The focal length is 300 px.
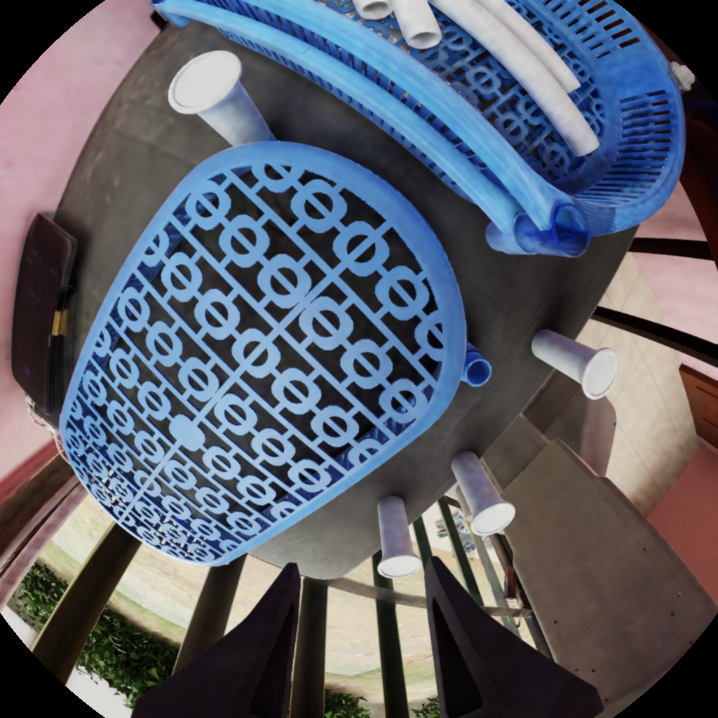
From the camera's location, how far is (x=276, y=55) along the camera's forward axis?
4.41 inches

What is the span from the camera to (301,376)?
0.13 metres

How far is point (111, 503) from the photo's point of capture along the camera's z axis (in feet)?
0.54

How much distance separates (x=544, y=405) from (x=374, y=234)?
73.0 cm

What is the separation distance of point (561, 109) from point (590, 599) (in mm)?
453

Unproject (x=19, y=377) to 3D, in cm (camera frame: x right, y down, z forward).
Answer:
(-34.3, 1.9, 16.5)

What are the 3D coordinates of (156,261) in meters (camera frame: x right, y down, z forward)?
(-0.094, -0.045, 0.114)

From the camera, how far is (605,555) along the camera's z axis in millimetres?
218

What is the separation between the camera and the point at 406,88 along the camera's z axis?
0.07m

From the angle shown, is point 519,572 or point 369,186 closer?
point 369,186

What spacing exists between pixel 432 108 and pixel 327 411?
0.13 meters

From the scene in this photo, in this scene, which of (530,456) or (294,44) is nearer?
(294,44)

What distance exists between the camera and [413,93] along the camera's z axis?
75 millimetres

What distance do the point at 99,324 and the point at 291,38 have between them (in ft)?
0.57

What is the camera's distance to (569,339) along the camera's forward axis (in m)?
0.16

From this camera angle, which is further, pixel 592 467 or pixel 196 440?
pixel 592 467

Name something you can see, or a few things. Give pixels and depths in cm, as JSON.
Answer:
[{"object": "black phone", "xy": [57, 249], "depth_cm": 13.6}, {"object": "blue plastic basket", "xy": [569, 197], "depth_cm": 8.4}, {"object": "blue plastic tray", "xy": [454, 361], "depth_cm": 13.3}, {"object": "white plastic cylinder", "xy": [395, 552], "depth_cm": 17.2}]

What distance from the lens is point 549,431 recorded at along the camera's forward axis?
0.60m
